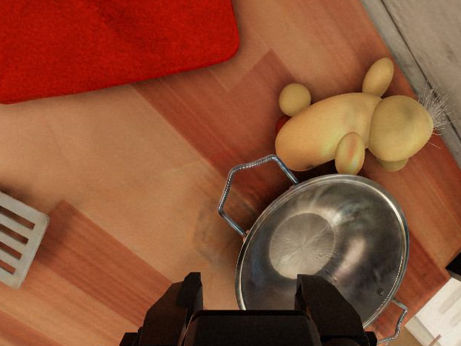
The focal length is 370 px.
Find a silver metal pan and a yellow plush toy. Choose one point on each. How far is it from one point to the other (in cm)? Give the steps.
Silver metal pan: at (353, 235), depth ≈ 21.1 cm
Yellow plush toy: at (333, 132), depth ≈ 17.2 cm
Gap in the image plane ≈ 5.6 cm
Depth gap = 21.1 − 17.2 = 3.9 cm
Distance = √(gap in the image plane² + depth gap²) = √(5.6² + 3.9²) = 6.8 cm
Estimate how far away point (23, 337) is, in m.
0.18
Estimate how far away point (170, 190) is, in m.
0.18
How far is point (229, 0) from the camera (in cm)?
15.5
